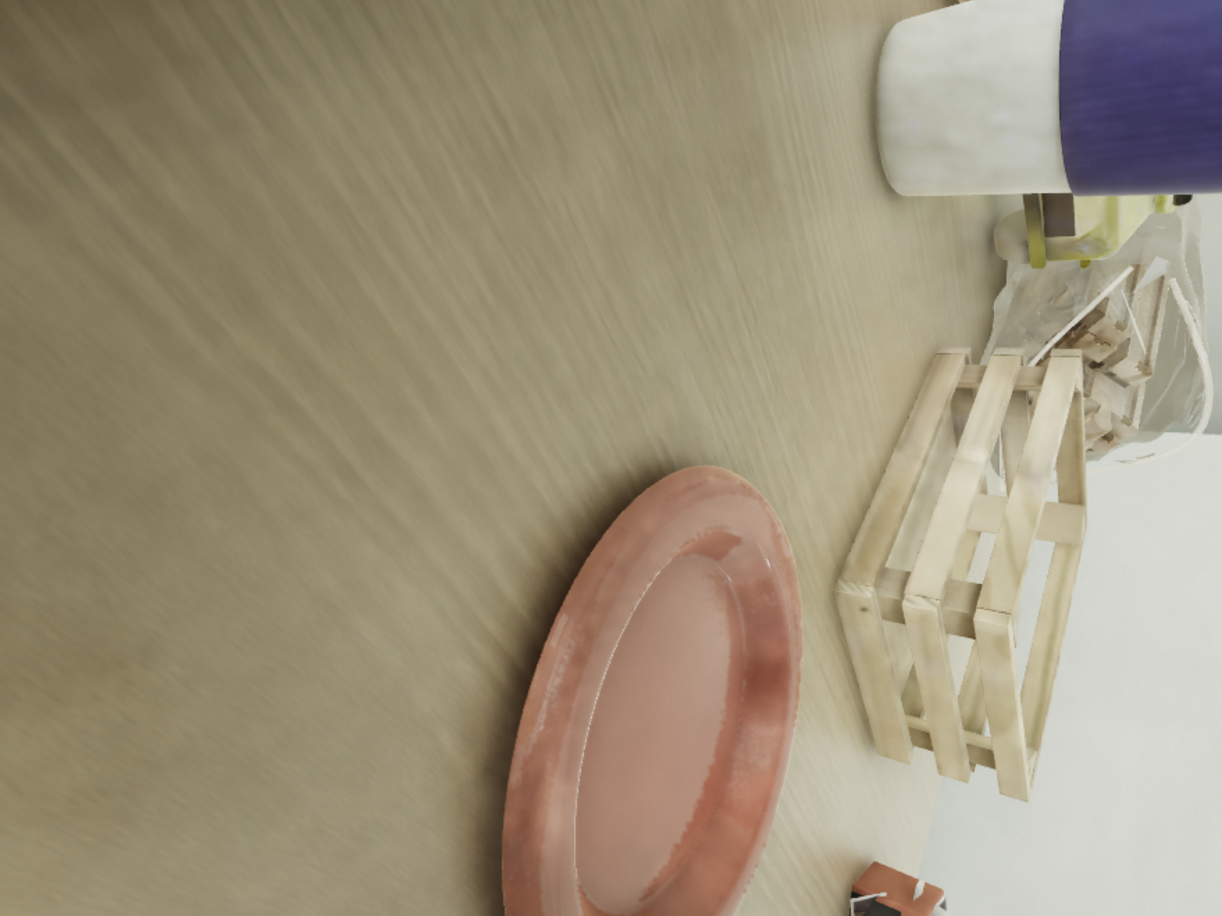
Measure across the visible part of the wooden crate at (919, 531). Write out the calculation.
Real span ~ 18.1 cm
Edge pixels: (921, 747), (1003, 347)
Span in pixels = sqrt((1003 - 921)**2 + (747 - 347)**2) = 408 px
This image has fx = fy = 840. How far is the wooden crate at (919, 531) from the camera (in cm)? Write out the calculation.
Distance = focal length * real span / span in pixels = 840 * 18.1 / 408 = 37.3 cm
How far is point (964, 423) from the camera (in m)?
0.420
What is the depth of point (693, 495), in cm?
20.0
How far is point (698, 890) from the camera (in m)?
0.227
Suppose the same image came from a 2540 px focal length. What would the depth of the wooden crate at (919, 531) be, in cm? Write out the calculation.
Distance = focal length * real span / span in pixels = 2540 * 18.1 / 408 = 112.7 cm
